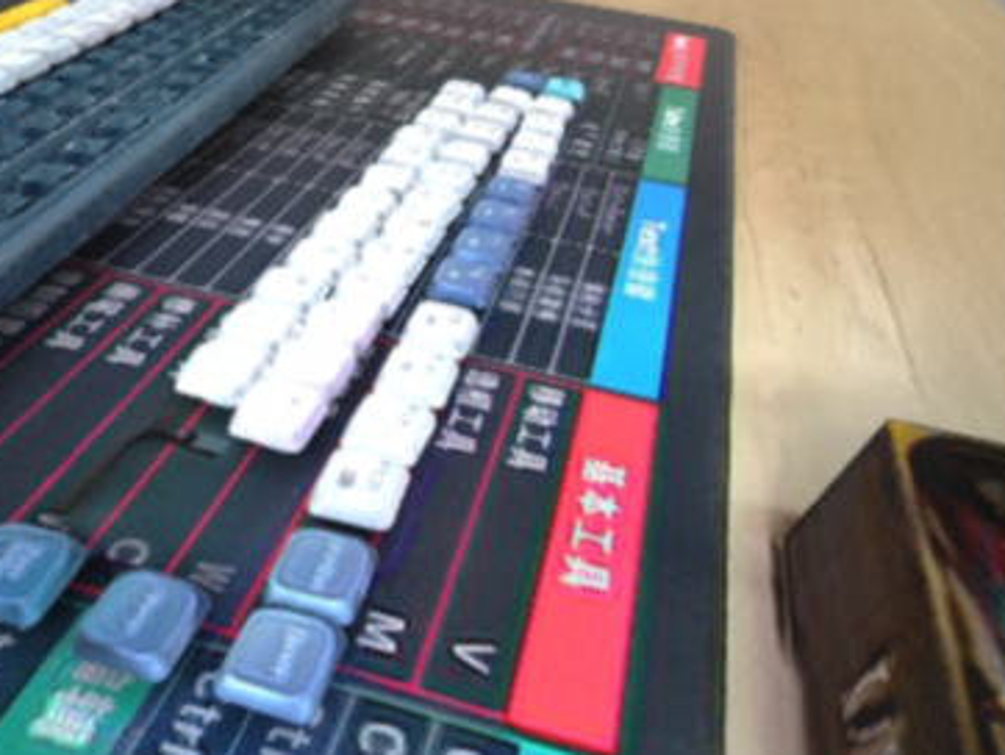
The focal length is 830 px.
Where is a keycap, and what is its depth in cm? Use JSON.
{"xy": [456, 184], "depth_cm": 27.6}
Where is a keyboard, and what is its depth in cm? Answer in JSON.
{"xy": [43, 154], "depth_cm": 23.2}
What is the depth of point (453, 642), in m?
0.152
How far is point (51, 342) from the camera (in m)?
0.208
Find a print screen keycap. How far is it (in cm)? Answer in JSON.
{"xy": [323, 570], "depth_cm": 14.8}
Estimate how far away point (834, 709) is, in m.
0.136
